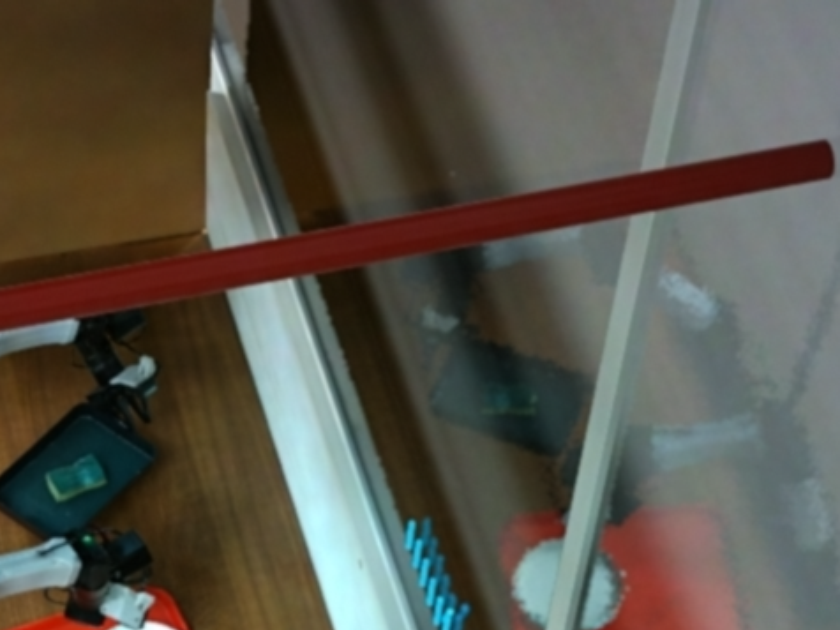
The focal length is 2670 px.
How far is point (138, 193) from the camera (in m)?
4.94
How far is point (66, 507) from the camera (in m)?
4.66
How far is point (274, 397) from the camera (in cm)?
469.9
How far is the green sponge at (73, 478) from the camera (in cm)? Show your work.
True size: about 9.9 cm
Edge pixels: (49, 488), (101, 467)
Size in pixels = sqrt((101 - 49)^2 + (488 - 467)^2) = 56 px
Distance from the camera = focal length * true size / size in pixels = 2670 * 9.9 / 56 = 472.0 cm
